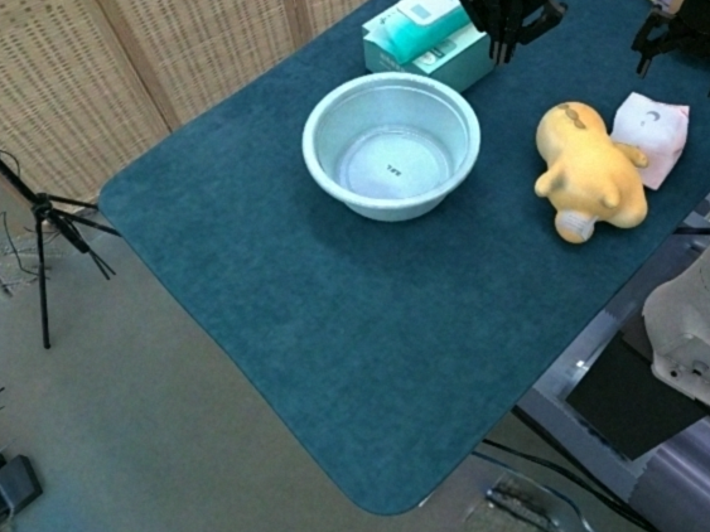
Seen from the camera, the yellow plush toy at (578, 172) lies at a depth of 78 cm.
The distance from the camera to the light blue basin at (386, 119) comes out to 95 cm.
The distance from the camera to the teal wipes pack at (445, 14) is 90 cm.
Between pixel (386, 150) and pixel (64, 104), the nearer to the camera turns out to be pixel (386, 150).
Between pixel (454, 75) and pixel (508, 342), the nearer to the camera turns out to be pixel (508, 342).
Pixel (121, 78) has a depth from the camera of 152 cm.
